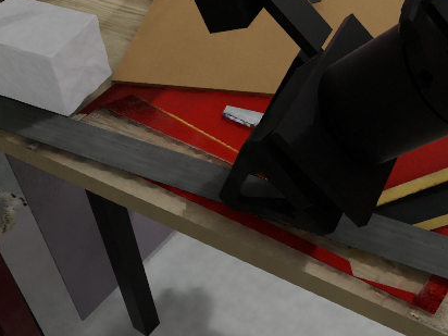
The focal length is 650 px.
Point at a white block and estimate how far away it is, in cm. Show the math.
Position in the image: (24, 32)
Edge pixels: (25, 103), (50, 4)
Size in pixels = √((50 - 25)² + (103 - 4)²) = 102 px
True size ≈ 7.6 cm
Depth = focal length · true size / size in pixels = 650 · 7.6 / 102 = 48.4 cm
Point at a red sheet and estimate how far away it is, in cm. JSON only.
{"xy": [162, 115], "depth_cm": 47.2}
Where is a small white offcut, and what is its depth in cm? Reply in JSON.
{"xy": [246, 115], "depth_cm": 45.9}
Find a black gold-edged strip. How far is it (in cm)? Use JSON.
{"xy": [421, 208], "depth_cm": 39.3}
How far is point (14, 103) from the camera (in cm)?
49.0
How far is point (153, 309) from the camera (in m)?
1.175
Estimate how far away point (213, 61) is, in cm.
50.5
